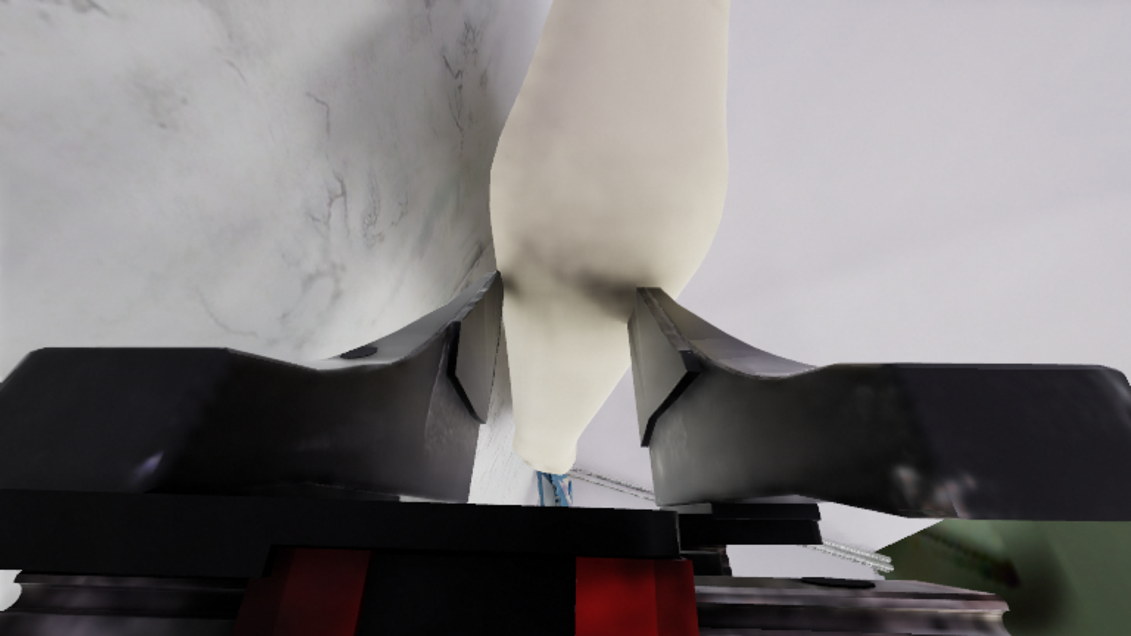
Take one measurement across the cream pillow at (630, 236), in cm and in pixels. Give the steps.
Real size ≈ 6.7 cm
Edges: (493, 235), (714, 237)
Apparent size = √((714 − 493)² + (237 − 235)²) = 221 px
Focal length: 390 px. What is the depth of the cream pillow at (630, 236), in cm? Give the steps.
Depth = focal length × real size / apparent size = 390 × 6.7 / 221 = 11.8 cm
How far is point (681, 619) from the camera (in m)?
0.026
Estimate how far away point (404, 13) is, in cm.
18.2
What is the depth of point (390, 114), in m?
0.188
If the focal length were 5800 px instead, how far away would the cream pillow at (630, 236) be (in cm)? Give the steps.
Depth = focal length × real size / apparent size = 5800 × 6.7 / 221 = 175.8 cm
